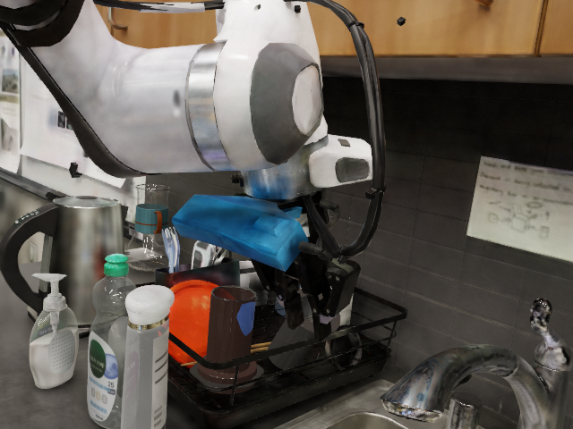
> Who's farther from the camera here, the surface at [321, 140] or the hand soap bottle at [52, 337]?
The hand soap bottle at [52, 337]
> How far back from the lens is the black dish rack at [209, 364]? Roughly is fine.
25 inches
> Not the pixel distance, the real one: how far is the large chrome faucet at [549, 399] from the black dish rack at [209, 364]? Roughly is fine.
16 inches
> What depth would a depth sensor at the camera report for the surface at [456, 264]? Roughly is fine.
34 inches
